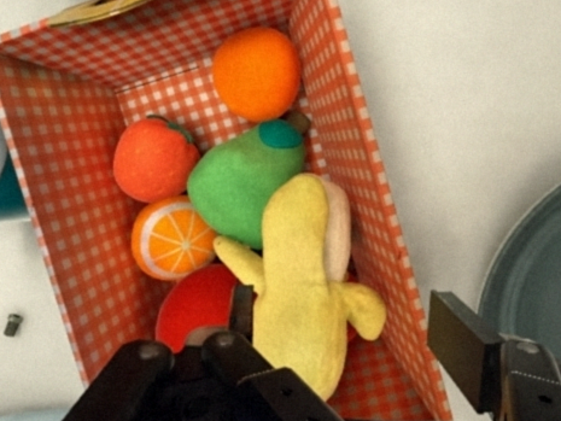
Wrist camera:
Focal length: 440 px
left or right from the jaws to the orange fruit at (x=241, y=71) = left
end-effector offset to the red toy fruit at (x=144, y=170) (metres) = left by 0.10, up by 0.04, forward by 0.10
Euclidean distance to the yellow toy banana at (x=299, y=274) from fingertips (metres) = 0.04
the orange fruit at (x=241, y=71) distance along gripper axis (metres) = 0.10
